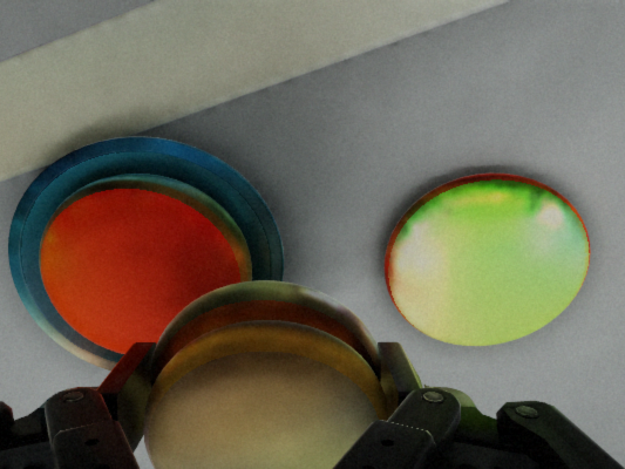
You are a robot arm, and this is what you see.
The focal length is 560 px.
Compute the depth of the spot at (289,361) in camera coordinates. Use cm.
13.6 centimeters.
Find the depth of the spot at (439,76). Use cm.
18.9 centimeters.
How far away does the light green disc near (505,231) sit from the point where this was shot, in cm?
20.1 centimeters.
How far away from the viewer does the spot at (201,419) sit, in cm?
13.9 centimeters.
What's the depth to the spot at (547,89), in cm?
19.0 centimeters.
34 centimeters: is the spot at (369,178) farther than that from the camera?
Nope.
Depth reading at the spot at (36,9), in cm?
18.3 centimeters.
